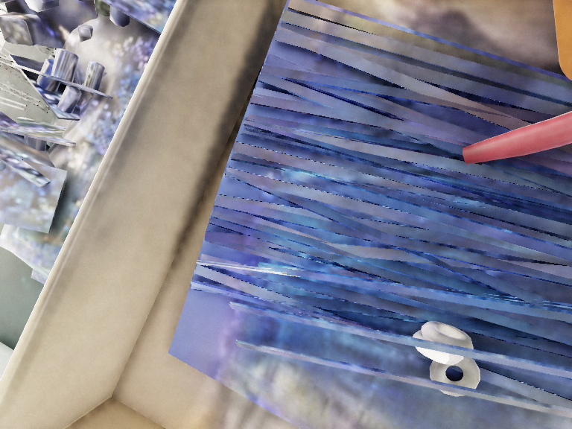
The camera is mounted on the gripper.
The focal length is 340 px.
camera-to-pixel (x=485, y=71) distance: 11.8 centimeters
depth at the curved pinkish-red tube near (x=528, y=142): 10.5 centimeters
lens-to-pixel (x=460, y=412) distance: 12.7 centimeters
